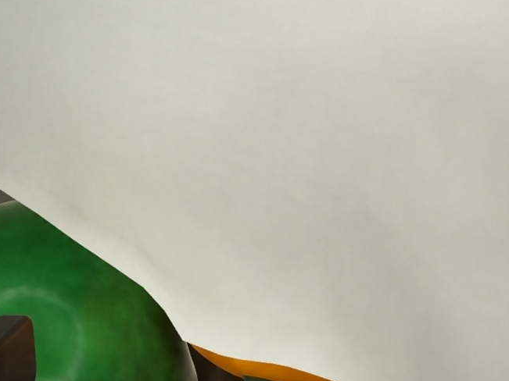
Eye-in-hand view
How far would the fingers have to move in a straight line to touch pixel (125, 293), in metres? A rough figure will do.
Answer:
Approximately 0.07 metres.
